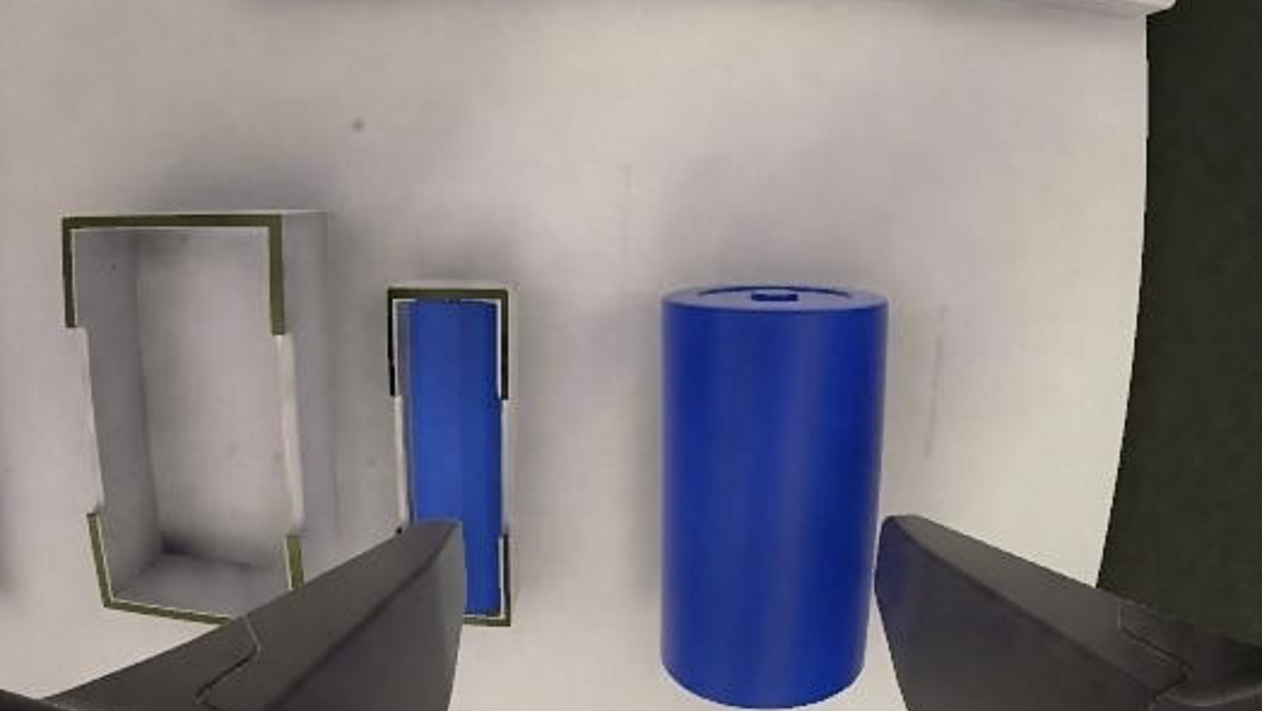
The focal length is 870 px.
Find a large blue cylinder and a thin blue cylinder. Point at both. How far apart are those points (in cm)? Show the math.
Large blue cylinder: at (779, 367), depth ≈ 10.7 cm
Thin blue cylinder: at (468, 341), depth ≈ 12.4 cm
Difference across the image ≈ 4.2 cm
Depth difference = 12.4 − 10.7 = 1.7 cm
Total distance = √(difference across the image² + depth difference²) = √(4.2² + 1.7²) = 4.5 cm
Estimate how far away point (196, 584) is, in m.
0.134
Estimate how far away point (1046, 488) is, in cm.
14.3
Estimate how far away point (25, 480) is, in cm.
14.2
